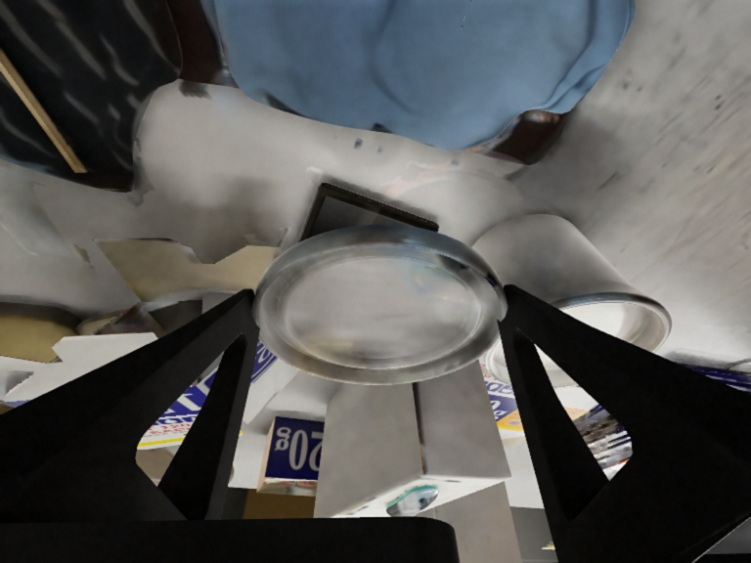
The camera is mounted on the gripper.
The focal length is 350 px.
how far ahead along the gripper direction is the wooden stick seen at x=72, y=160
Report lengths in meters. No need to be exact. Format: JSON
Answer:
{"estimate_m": 0.09}
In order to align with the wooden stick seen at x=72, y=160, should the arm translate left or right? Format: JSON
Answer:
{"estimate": "left"}
